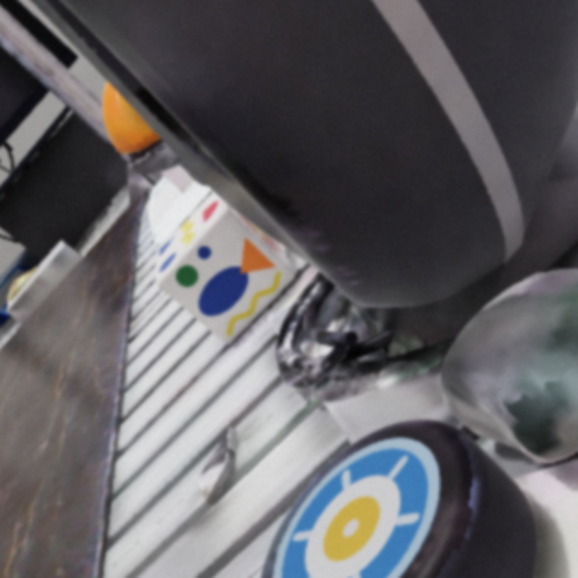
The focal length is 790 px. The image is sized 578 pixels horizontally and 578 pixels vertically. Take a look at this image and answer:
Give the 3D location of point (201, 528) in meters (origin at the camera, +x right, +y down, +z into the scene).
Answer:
(-0.038, 0.103, 0.328)

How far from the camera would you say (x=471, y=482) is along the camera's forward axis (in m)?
0.170

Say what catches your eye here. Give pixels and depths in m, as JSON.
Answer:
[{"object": "colourful patterned cube", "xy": [210, 280], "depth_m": 0.443}]

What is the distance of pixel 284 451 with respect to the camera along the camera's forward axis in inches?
12.62

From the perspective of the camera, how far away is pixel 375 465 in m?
0.199

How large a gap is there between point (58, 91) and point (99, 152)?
29.1 centimetres

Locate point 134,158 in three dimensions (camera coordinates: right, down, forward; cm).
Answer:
(-11.0, -8.8, 60.6)

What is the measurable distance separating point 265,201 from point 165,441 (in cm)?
26.5

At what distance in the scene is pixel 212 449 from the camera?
15.27 inches

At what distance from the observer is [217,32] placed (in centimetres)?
16.9

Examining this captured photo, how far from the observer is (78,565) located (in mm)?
392

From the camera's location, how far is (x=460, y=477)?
0.172 metres

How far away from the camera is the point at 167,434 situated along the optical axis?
0.437 metres

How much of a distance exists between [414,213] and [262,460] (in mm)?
163
